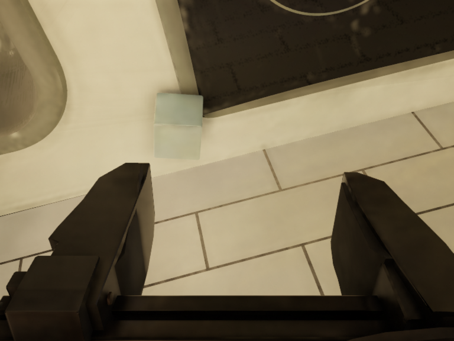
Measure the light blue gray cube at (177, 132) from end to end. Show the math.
True size ≈ 3.3 cm
Edge pixels: (176, 159), (179, 94)
Apparent size = sqrt((179 - 176)^2 + (159 - 94)^2) = 65 px
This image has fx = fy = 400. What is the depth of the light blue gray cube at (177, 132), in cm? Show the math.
Depth = focal length * true size / apparent size = 400 * 3.3 / 65 = 20.3 cm
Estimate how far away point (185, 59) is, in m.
0.192
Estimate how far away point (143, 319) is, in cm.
8.0
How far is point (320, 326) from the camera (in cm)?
7.5
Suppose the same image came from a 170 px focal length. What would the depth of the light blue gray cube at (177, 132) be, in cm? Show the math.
Depth = focal length * true size / apparent size = 170 * 3.3 / 65 = 8.6 cm
